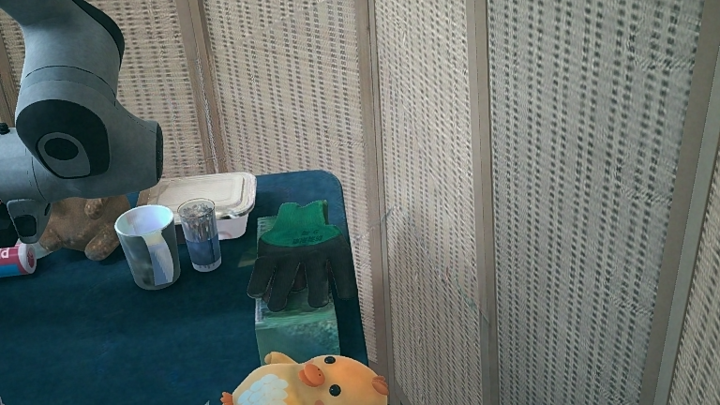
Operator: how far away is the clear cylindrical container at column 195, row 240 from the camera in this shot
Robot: 112.5cm.
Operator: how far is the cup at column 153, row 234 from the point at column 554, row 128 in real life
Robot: 53.8cm.
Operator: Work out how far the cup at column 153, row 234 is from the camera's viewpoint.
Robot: 107.1cm.
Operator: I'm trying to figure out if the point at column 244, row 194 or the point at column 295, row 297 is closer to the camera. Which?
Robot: The point at column 295, row 297.
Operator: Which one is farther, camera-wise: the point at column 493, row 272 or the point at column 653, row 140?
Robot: The point at column 493, row 272.
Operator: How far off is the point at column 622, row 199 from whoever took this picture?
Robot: 90.0cm.
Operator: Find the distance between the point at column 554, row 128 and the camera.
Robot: 97.5cm.
